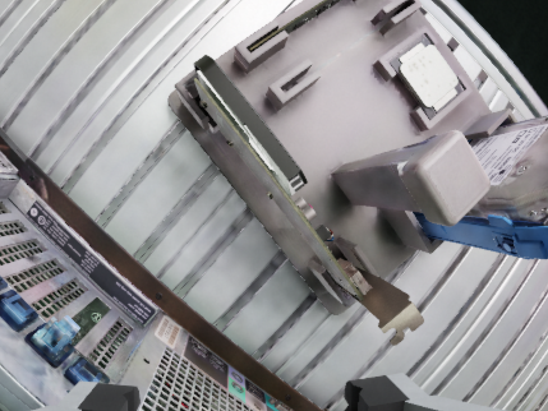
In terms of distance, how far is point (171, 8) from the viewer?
0.264 m

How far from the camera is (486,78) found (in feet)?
0.987

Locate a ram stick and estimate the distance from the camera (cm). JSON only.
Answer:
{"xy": [294, 24], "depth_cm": 25.2}

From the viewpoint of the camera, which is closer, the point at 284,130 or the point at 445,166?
the point at 445,166

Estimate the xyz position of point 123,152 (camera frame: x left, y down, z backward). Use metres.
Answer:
(0.111, -0.040, -0.263)

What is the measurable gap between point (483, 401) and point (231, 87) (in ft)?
1.212

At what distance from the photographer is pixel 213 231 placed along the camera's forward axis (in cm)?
27.2

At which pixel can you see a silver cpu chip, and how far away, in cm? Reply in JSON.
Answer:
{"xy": [420, 70], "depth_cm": 26.7}

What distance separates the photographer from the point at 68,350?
0.131m

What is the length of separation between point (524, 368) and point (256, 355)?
0.287m

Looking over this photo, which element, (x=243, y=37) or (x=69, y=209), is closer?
(x=69, y=209)

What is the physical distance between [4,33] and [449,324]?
47.5cm

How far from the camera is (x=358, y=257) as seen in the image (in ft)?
0.780

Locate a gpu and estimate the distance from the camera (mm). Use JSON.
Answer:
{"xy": [400, 317], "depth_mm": 156}

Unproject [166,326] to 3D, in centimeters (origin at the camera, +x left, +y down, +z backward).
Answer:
(7.0, 8.0, -23.5)

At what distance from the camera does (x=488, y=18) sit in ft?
3.935

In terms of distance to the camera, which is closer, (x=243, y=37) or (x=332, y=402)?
(x=243, y=37)

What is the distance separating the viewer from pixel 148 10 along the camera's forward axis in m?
0.261

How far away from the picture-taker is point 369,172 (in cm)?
20.2

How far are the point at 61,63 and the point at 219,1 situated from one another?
0.444 feet
